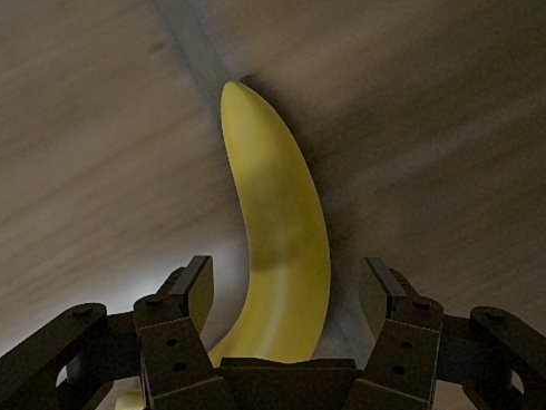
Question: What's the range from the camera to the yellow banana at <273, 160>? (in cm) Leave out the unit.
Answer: 14.7

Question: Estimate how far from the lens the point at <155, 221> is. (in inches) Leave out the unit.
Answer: 7.2

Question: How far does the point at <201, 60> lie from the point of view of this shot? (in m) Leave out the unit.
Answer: 0.174

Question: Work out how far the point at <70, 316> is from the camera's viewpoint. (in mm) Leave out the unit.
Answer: 100

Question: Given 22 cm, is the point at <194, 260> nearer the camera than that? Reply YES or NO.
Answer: YES.

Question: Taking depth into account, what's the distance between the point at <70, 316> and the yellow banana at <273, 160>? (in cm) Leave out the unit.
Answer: 8.8

